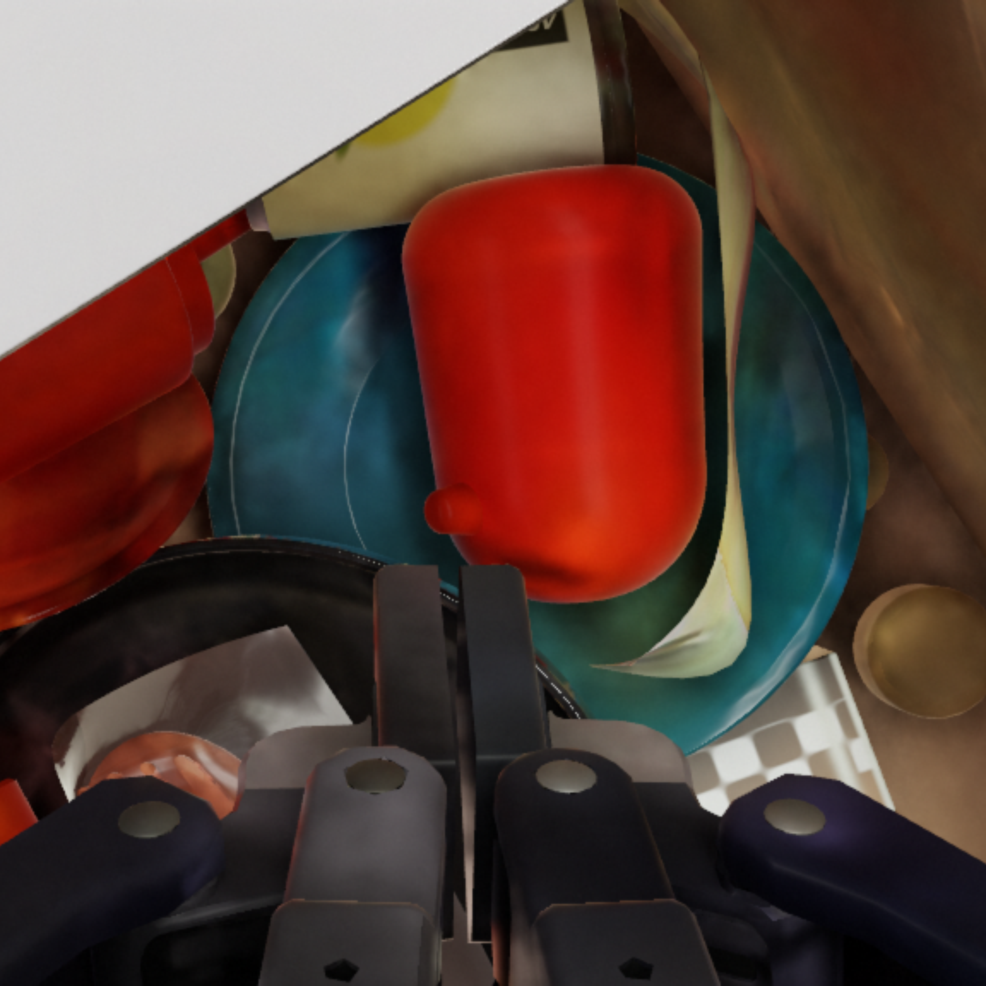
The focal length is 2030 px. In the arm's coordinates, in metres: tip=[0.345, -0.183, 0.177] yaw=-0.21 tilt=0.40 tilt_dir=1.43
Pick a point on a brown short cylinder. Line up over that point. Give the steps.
Brown short cylinder: at (954, 654)
Where the gripper would land: (446, 569)
Offset right in the picture ≈ 0.076 m
Offset up in the picture ≈ -0.011 m
Picture right, in the arm's axes = (cos(yaw), sin(yaw)) = (cos(-0.21), sin(-0.21)) = (0.978, -0.208)
Picture up, in the arm's axes = (-sin(yaw), cos(yaw)) = (0.208, 0.978)
Move = offset right × picture right + offset up × picture up = 0.076 × (0.978, -0.208) + (-0.011) × (0.208, 0.978) = (0.072, -0.027) m
Goal = tip + move = (0.345, -0.183) + (0.072, -0.027) = (0.417, -0.210) m
Length of the move = √(0.072² + (-0.027)²) = 0.077 m
Lined up before moving (within 0.02 m)? 0.077 ≥ 0.02, so no
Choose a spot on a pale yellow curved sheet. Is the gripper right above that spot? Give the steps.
Pale yellow curved sheet: at (724, 634)
Where the gripper would land: (446, 569)
Offset right in the picture ≈ 0.039 m
Offset up in the picture ≈ -0.007 m
Picture right, in the arm's axes = (cos(yaw), sin(yaw)) = (cos(-0.21), sin(-0.21)) = (0.978, -0.208)
Picture up, in the arm's axes = (-sin(yaw), cos(yaw)) = (0.208, 0.978)
Move = offset right × picture right + offset up × picture up = 0.039 × (0.978, -0.208) + (-0.007) × (0.208, 0.978) = (0.037, -0.015) m
Goal = tip + move = (0.345, -0.183) + (0.037, -0.015) = (0.382, -0.198) m
Length of the move = √(0.037² + (-0.015)²) = 0.040 m
Lined up (within 0.02 m)? 0.040 ≥ 0.02, so no
